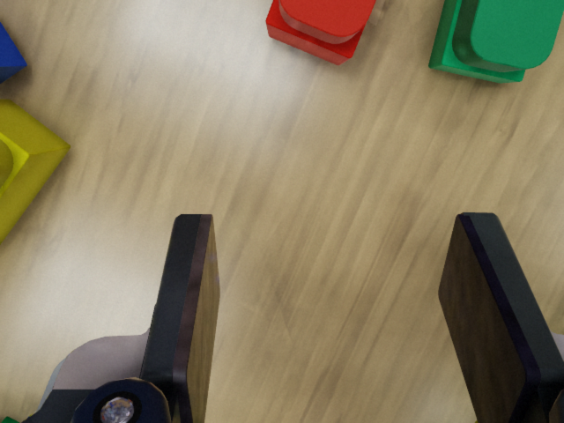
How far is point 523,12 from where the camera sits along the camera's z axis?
0.583ft

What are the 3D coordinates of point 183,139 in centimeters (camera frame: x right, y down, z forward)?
(-4.1, -3.0, 22.6)

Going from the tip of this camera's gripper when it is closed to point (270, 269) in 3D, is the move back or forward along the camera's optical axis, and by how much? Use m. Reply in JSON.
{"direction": "forward", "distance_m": 0.126}

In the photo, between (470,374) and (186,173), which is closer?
(470,374)

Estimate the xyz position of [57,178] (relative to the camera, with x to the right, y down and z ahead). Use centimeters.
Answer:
(-9.4, -1.4, 22.9)

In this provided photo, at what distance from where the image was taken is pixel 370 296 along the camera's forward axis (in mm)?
239

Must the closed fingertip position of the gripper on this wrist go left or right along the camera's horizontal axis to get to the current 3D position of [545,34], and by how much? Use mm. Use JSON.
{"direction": "right", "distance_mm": 77}

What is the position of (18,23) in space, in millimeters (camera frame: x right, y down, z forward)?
(-105, -75, 217)

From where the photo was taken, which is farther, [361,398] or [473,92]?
[361,398]

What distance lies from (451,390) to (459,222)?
172mm

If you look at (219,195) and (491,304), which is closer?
(491,304)

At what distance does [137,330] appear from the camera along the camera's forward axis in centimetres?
24.2

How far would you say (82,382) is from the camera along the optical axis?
7.6cm

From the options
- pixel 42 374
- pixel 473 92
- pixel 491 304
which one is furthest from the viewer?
pixel 42 374

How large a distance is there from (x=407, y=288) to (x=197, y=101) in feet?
0.394

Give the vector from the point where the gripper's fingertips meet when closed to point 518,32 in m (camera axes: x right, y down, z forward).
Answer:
(0.068, -0.067, 0.068)

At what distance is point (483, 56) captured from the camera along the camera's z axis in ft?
0.592

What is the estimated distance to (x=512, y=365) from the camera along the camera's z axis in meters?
0.078

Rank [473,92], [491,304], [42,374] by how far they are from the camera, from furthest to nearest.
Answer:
[42,374]
[473,92]
[491,304]

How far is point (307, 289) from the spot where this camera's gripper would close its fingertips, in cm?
13.0

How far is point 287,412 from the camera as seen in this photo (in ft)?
0.821

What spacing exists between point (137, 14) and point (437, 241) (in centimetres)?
15.5

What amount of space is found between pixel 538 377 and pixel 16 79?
218 millimetres

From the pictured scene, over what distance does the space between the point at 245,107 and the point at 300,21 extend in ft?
0.220

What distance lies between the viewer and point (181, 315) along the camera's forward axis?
8.2cm

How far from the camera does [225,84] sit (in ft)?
0.725

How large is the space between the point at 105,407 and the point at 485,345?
5.9cm
